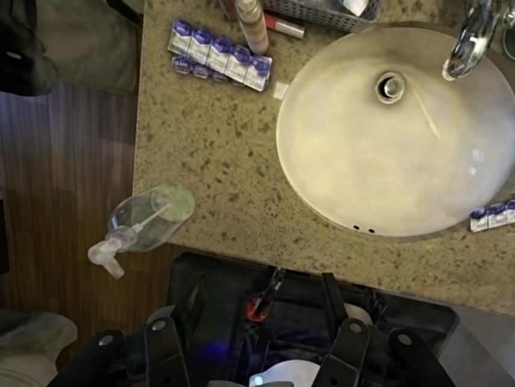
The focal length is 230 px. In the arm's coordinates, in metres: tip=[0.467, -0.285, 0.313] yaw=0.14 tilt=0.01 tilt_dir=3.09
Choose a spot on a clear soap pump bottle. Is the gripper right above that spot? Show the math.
Clear soap pump bottle: at (159, 219)
Where the gripper would land: (275, 187)
Gap right in the picture ≈ -0.146 m
Gap up in the picture ≈ -0.016 m
Picture right, in the arm's axes = (cos(yaw), sin(yaw)) = (cos(0.14), sin(0.14)) = (0.990, 0.140)
Picture up, in the arm's axes = (-sin(yaw), cos(yaw)) = (-0.140, 0.990)
Move = gap right × picture right + gap up × picture up = -0.146 × (0.990, 0.140) + (-0.016) × (-0.140, 0.990) = (-0.142, -0.036) m
New position = tip + move = (0.467, -0.285) + (-0.142, -0.036) = (0.325, -0.321) m
Distance to move = √((-0.142)² + (-0.036)²) = 0.146 m
Lined up (within 0.02 m)? 0.146 ≥ 0.02, so no
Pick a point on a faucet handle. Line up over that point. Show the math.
Faucet handle: at (514, 9)
Where the gripper would land: (275, 187)
Gap right in the picture ≈ 0.236 m
Gap up in the picture ≈ 0.209 m
Picture right, in the arm's axes = (cos(yaw), sin(yaw)) = (cos(0.14), sin(0.14)) = (0.990, 0.140)
Picture up, in the arm's axes = (-sin(yaw), cos(yaw)) = (-0.140, 0.990)
Move = gap right × picture right + gap up × picture up = 0.236 × (0.990, 0.140) + 0.209 × (-0.140, 0.990) = (0.204, 0.240) m
New position = tip + move = (0.467, -0.285) + (0.204, 0.240) = (0.671, -0.045) m
Distance to move = √(0.204² + 0.240²) = 0.315 m
Lined up before moving (within 0.02 m)? 0.315 ≥ 0.02, so no
